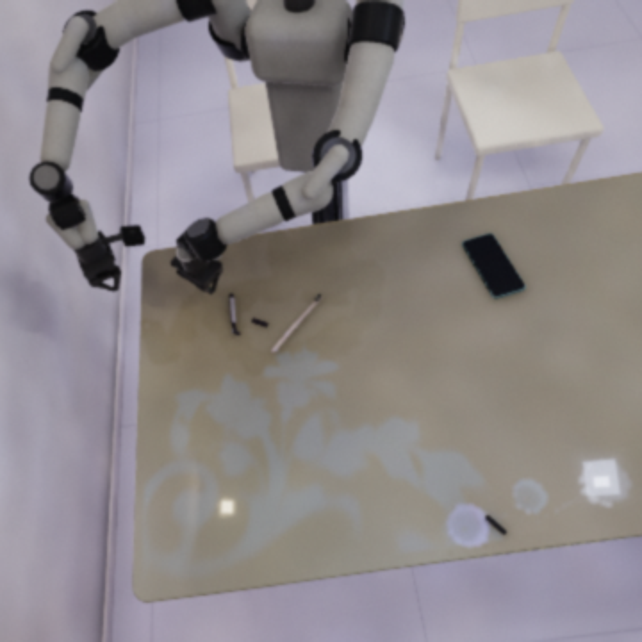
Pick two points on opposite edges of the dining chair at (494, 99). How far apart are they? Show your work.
Physical size ≈ 51.2 cm
Edges: (444, 99), (588, 99)
Size in the image = 588 - 444 = 144 px
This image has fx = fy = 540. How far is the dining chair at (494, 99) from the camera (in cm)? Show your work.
Distance = focal length · physical size / size in the image = 540 · 51.2 / 144 = 192.0 cm
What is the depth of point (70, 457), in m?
1.572
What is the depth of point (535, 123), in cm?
182.8
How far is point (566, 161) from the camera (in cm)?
233.0
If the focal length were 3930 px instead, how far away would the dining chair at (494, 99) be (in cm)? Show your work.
Distance = focal length · physical size / size in the image = 3930 · 51.2 / 144 = 1397.3 cm
